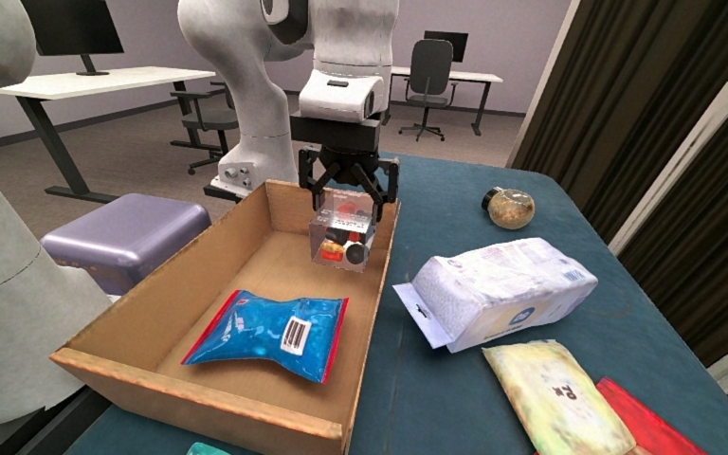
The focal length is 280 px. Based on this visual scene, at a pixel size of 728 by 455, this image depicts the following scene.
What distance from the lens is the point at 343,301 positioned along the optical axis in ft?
1.253

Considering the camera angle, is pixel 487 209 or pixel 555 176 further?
pixel 555 176

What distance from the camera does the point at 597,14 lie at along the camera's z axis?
2.838 ft

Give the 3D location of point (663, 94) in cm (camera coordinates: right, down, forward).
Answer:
(87.7, -39.0, 81.2)

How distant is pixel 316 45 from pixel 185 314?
366 millimetres

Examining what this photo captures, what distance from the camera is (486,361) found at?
36.6 centimetres

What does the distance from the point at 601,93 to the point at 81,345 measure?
4.429ft

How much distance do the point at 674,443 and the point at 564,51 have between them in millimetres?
1125

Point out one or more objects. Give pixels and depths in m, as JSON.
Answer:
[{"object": "clear box", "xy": [346, 229], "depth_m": 0.378}, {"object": "beige packaged food bag", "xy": [561, 420], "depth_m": 0.284}, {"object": "round jar", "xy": [514, 214], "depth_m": 0.601}, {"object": "blue snack bag", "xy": [289, 333], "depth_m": 0.316}]

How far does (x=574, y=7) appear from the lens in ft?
2.938

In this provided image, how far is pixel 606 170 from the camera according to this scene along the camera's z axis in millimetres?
968

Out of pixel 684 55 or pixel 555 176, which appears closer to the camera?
pixel 684 55

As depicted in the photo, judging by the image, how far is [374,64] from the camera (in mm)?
281

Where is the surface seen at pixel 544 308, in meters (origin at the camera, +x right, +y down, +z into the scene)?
(0.235, 0.105, 0.360)

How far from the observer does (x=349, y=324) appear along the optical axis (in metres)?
0.398

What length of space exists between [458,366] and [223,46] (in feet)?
2.016

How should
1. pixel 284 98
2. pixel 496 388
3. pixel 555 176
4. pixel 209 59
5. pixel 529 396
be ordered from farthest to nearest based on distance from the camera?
pixel 555 176 > pixel 284 98 > pixel 209 59 > pixel 496 388 > pixel 529 396

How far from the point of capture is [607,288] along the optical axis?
0.493 meters
